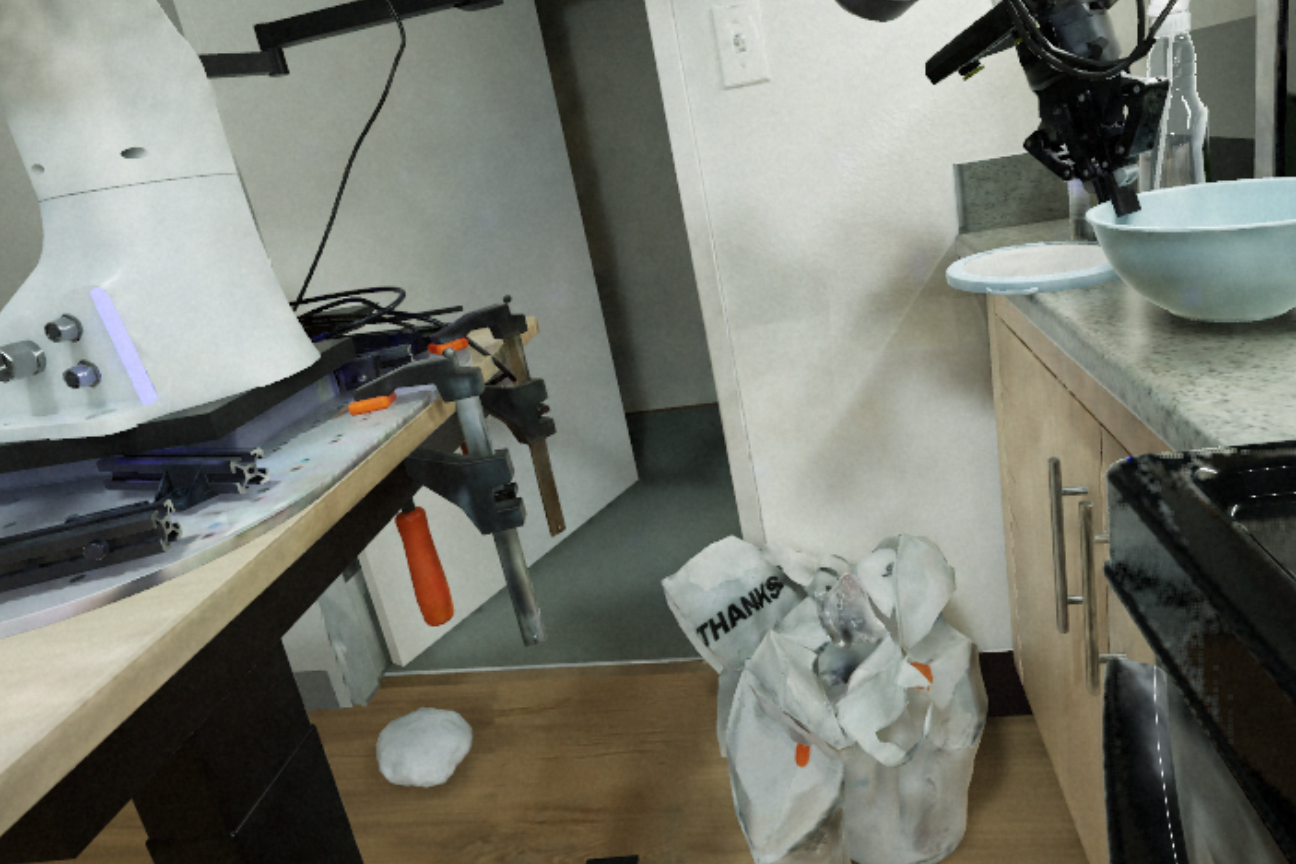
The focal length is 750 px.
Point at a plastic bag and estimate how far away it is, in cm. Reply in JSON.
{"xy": [885, 756], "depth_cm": 90.2}
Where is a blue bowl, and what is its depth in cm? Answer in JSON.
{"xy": [1160, 251], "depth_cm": 50.9}
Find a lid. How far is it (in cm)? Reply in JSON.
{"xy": [996, 271], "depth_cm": 78.5}
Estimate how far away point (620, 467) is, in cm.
238.7
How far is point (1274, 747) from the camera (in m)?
0.179
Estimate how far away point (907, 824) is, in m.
1.050
